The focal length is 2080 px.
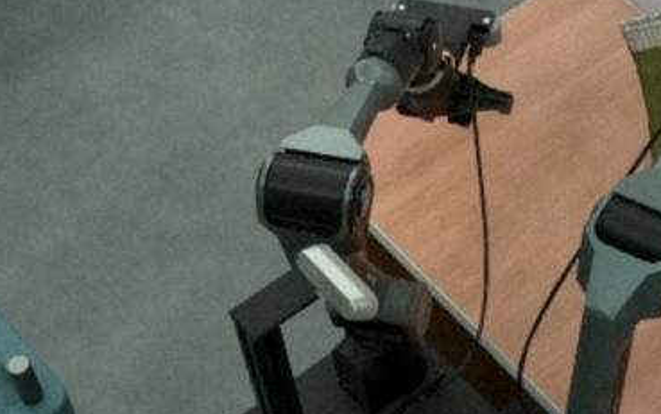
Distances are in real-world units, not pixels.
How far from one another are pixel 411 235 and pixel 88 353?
0.993 meters

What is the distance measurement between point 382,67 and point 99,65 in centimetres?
168.8

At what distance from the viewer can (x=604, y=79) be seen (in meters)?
2.493

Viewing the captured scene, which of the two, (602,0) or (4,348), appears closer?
(4,348)

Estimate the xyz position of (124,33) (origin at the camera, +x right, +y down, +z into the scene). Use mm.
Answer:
(-362, -306, 3664)

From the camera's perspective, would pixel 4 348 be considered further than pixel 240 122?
No

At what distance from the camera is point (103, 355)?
10.612ft

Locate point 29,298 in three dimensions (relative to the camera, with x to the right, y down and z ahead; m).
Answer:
(-0.477, 0.145, 3.324)

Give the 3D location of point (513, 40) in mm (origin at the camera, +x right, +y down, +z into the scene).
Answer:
(225, -206, 2553)

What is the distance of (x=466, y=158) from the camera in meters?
2.445

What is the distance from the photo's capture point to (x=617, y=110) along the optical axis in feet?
8.073

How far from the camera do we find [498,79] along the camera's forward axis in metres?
2.516

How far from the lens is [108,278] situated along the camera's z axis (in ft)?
10.916

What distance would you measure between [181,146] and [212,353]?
1.417 ft

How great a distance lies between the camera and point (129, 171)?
346.2 centimetres

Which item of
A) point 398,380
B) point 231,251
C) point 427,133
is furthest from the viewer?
point 231,251

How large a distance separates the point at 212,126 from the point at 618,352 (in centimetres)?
172.2

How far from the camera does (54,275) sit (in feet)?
10.980

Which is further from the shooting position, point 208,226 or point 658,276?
point 208,226

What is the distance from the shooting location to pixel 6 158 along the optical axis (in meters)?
3.516

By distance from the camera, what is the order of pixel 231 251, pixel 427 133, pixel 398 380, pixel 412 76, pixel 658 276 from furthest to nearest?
pixel 231 251, pixel 427 133, pixel 398 380, pixel 412 76, pixel 658 276

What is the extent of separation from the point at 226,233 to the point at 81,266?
0.237 m

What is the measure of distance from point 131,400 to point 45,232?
0.378 m
